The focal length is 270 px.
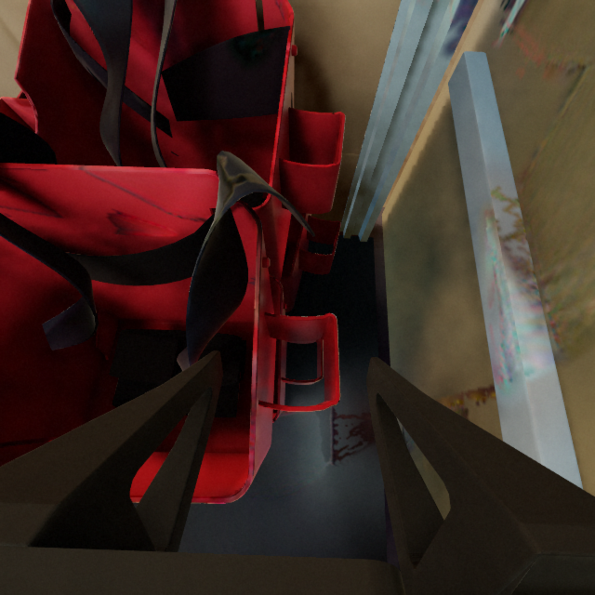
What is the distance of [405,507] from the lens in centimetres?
8.5

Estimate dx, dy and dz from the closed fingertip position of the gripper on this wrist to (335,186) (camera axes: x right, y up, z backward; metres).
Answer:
(0.025, 0.099, -0.054)

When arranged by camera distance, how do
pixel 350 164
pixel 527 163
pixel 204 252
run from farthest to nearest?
pixel 350 164 > pixel 527 163 > pixel 204 252

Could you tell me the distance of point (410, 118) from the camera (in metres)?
0.230

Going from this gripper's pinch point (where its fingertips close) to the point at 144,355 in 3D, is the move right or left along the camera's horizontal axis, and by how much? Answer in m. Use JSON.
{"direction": "left", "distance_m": 0.107}

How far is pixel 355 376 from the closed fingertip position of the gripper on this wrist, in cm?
24.7

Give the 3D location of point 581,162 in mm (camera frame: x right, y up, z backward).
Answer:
(124, 59, -120)

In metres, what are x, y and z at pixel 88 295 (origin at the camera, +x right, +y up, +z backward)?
(-0.091, 0.001, -0.119)

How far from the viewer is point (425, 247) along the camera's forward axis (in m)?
0.268

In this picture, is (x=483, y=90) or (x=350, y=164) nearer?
(x=483, y=90)

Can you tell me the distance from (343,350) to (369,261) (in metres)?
0.136

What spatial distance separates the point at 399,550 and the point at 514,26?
0.273 meters

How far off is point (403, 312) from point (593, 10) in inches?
9.61

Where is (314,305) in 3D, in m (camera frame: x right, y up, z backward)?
(0.024, -0.011, -0.375)

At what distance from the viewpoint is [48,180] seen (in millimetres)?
104

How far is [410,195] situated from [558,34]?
0.180m

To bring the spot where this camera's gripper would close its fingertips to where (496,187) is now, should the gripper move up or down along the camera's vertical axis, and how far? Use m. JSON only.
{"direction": "up", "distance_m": 0.091}

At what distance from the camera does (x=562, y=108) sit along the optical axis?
0.426 ft

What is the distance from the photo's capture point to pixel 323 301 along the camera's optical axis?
1.236 ft

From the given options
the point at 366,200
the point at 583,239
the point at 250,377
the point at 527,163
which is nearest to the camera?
the point at 583,239

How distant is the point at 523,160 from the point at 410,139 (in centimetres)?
11.9

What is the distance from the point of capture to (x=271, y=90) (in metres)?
0.172

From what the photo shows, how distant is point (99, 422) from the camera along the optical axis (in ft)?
0.205

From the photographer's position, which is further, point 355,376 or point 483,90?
point 355,376

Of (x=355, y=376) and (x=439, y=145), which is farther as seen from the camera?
(x=355, y=376)

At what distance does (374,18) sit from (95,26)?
16.9cm

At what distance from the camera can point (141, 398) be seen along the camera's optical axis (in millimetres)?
74
